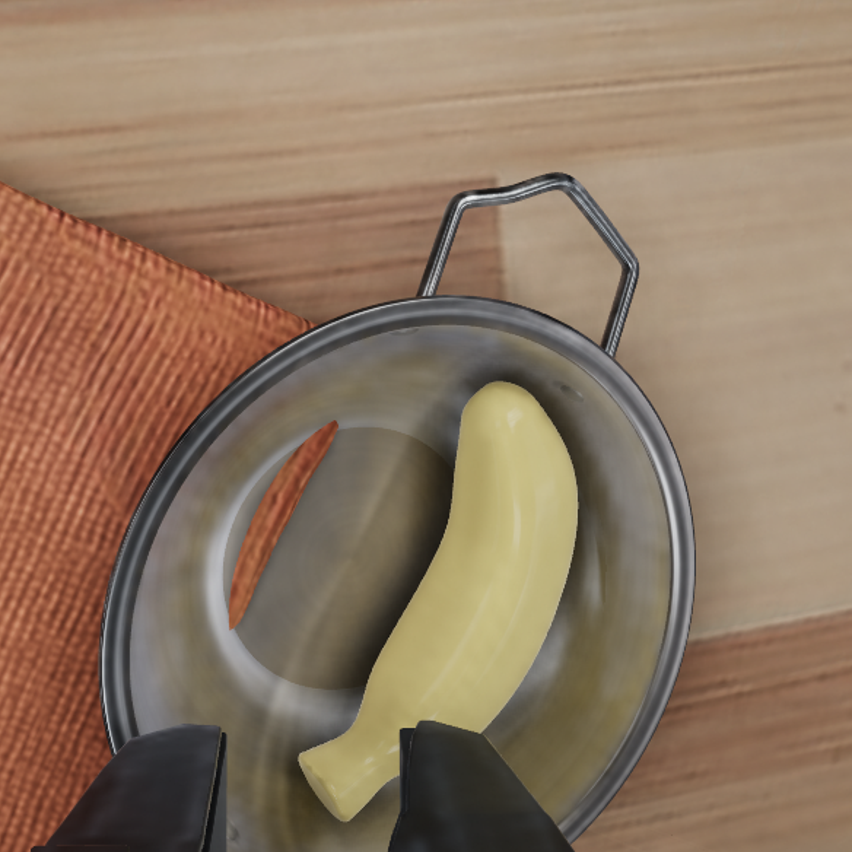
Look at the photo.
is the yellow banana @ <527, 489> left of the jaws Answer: nope
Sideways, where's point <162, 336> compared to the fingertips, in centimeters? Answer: 2.3 cm left
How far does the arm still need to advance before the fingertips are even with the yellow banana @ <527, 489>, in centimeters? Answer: 3.6 cm
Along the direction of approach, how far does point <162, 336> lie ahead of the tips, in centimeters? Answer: 4.1 cm
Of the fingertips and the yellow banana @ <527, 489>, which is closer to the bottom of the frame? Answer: the fingertips
